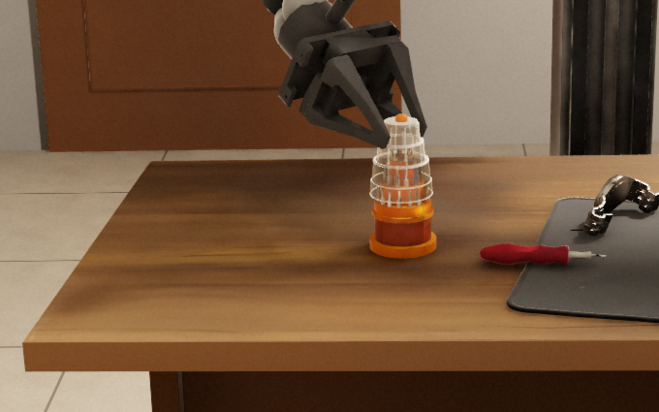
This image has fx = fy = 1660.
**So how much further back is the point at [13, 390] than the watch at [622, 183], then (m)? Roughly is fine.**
approx. 1.5 metres

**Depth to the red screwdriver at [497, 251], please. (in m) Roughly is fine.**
approx. 1.3 metres

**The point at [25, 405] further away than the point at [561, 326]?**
yes

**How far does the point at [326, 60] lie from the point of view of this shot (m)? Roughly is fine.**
approx. 1.4 metres

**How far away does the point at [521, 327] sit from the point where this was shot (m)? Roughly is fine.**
approx. 1.2 metres

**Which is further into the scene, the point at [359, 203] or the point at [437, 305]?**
the point at [359, 203]

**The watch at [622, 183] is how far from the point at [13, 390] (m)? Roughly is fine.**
approx. 1.7 metres

